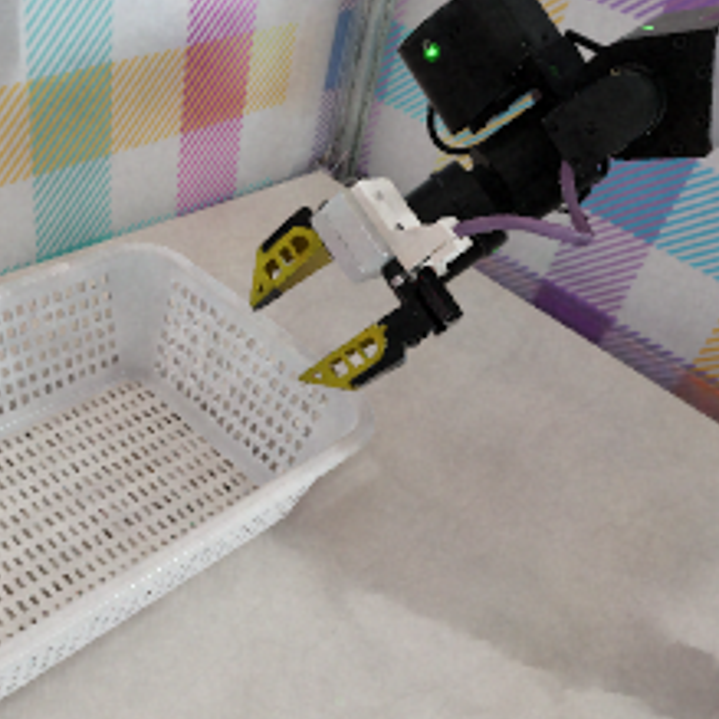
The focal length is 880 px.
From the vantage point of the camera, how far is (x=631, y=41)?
45.6 centimetres

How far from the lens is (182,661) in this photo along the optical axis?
20.87 inches

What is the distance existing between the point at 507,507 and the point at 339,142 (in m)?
0.567

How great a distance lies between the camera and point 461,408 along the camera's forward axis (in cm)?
78.8

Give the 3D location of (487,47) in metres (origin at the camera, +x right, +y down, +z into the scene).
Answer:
(0.064, -0.164, 0.508)

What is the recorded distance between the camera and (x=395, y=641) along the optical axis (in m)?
0.582

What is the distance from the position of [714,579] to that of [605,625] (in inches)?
4.38

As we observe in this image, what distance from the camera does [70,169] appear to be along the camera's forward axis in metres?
0.820

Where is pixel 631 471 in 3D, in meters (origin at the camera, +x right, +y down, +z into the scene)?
(0.221, 0.096, 0.773)

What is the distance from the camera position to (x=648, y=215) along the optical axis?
921 mm

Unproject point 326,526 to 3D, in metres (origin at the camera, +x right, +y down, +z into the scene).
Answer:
(-0.026, 0.125, 0.646)

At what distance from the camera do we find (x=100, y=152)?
33.02 inches

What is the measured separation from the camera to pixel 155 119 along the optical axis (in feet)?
2.866

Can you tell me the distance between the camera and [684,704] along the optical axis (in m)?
0.600
